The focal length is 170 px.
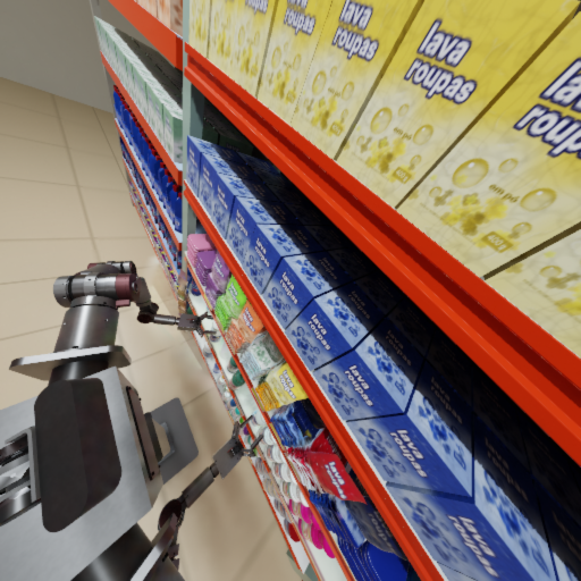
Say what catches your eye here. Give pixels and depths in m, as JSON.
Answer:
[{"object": "white bag", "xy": [260, 352], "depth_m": 0.711}]

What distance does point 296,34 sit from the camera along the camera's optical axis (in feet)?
0.93

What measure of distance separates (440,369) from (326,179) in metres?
0.53

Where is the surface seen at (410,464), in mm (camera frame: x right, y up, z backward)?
(228, -331, -323)

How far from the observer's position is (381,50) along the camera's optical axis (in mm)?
212

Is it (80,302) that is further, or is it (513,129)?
(80,302)

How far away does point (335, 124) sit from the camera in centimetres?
27.0

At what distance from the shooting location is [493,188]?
0.580 ft

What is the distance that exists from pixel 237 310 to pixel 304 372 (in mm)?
382

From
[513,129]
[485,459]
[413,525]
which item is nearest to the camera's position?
[513,129]

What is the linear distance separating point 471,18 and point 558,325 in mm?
312

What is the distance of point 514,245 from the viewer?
6.91 inches

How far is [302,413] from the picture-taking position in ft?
2.06

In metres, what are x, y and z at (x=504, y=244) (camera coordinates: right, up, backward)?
(0.226, 0.049, -0.180)

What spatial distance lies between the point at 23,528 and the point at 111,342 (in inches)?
12.51

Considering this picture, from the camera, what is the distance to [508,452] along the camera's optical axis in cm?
36.6

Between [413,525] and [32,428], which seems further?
[413,525]

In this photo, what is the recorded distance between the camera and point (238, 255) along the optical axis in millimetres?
594
